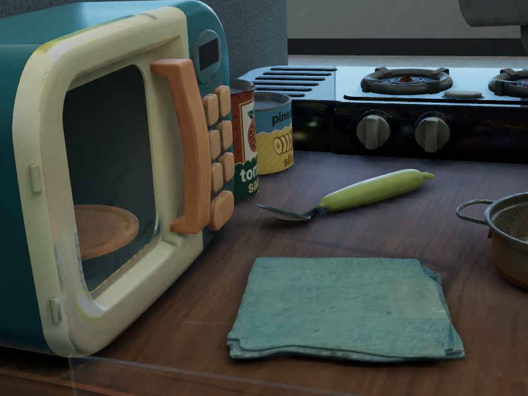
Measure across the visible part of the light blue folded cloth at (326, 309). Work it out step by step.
Actual span ≈ 10.7 cm
Edges: (239, 308), (448, 311)
Span in pixels = √((448 − 239)² + (311 − 308)²) = 209 px
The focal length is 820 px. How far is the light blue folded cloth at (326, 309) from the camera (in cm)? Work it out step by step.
Distance from the camera = focal length × actual span / span in pixels = 820 × 10.7 / 209 = 42.0 cm
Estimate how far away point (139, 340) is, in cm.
42.5
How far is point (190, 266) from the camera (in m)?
0.508
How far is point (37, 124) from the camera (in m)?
0.342
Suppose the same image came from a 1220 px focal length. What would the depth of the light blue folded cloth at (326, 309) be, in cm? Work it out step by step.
Distance from the camera = focal length × actual span / span in pixels = 1220 × 10.7 / 209 = 62.5 cm
